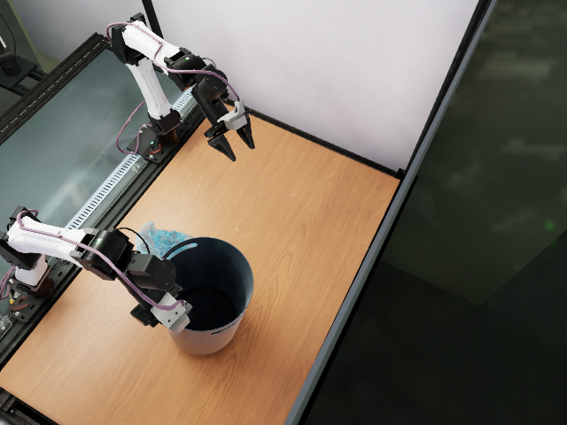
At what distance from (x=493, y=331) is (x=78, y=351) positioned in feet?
5.630

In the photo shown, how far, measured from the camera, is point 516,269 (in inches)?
73.42

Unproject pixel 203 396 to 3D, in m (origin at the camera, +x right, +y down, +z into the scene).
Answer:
(-0.206, 0.472, 1.242)

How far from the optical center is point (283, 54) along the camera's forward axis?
1.520 metres

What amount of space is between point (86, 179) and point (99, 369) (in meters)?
0.622

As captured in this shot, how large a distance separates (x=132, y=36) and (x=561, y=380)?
6.932 ft

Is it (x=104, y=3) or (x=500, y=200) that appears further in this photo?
(x=104, y=3)

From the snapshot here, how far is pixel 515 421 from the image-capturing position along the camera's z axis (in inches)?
77.08

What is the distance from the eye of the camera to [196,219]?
1.506 m

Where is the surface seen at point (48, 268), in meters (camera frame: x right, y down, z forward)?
(-0.609, 0.146, 1.251)

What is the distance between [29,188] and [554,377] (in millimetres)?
2171

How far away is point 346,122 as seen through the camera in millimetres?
1622

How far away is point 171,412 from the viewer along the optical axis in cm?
122.0

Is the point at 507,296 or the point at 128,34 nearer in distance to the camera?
the point at 128,34

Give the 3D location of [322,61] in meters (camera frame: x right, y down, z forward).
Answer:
(0.117, -0.458, 1.466)

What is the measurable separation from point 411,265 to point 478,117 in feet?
3.154

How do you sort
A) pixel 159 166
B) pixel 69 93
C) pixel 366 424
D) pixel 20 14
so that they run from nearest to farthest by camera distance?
pixel 159 166 → pixel 69 93 → pixel 366 424 → pixel 20 14

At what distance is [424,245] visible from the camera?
2.034m

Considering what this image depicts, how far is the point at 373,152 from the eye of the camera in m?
1.674

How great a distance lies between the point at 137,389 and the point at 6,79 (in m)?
1.239

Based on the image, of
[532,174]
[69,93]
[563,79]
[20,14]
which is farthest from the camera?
[20,14]

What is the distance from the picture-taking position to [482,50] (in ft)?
4.034

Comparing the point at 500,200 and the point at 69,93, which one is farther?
the point at 69,93
